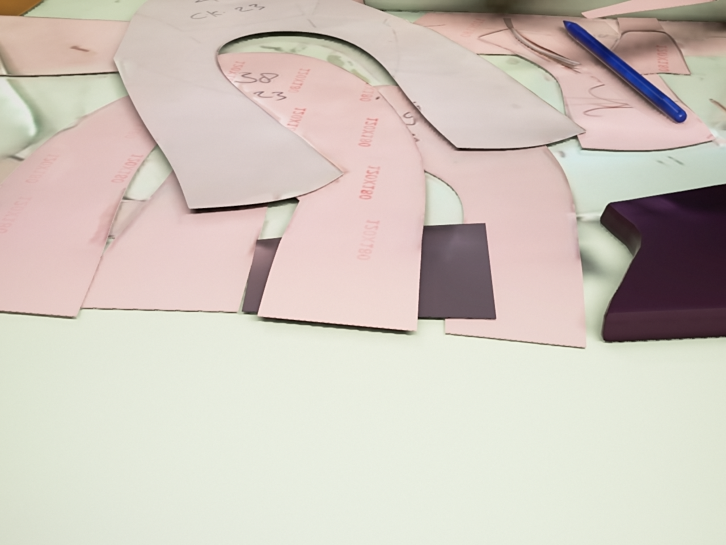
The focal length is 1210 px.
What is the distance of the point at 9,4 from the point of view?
74.1cm

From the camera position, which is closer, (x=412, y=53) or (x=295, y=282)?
(x=295, y=282)

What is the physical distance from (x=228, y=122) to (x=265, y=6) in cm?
16.9

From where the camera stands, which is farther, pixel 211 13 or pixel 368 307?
pixel 211 13

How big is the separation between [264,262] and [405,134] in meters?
0.13

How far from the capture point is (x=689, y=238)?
0.48 m

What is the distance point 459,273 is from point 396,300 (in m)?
0.04

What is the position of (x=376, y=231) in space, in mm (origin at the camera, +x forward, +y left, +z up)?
(506, -6, 17)

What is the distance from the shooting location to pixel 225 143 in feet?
1.87

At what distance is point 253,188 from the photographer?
53.3cm

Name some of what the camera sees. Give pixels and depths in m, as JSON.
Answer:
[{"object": "blue pen", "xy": [623, 67], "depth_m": 0.652}]

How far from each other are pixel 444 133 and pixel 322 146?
0.06m

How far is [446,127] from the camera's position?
0.59 metres

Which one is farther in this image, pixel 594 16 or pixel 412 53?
pixel 412 53

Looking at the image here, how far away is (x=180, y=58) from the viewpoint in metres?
0.66

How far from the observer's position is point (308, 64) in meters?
0.66

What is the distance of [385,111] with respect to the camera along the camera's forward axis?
1.999 feet

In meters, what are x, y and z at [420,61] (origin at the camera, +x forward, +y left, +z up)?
(0.666, -0.032, 0.116)
